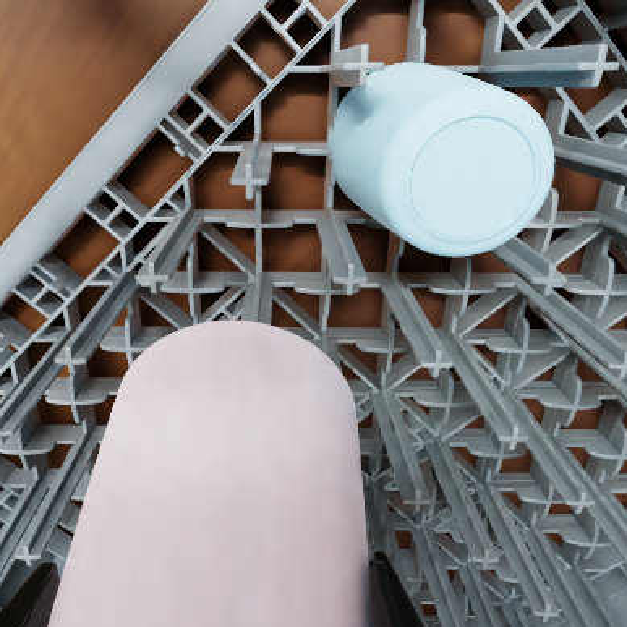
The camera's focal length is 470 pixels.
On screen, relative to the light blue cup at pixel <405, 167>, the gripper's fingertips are lower.
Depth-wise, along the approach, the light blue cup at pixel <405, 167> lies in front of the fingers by 82 mm.
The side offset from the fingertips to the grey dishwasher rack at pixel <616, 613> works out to 260 mm right.
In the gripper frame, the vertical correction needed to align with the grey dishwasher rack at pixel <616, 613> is 266 mm down.
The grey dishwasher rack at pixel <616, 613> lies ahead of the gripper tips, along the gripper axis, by 146 mm.
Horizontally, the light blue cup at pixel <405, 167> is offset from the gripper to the right.
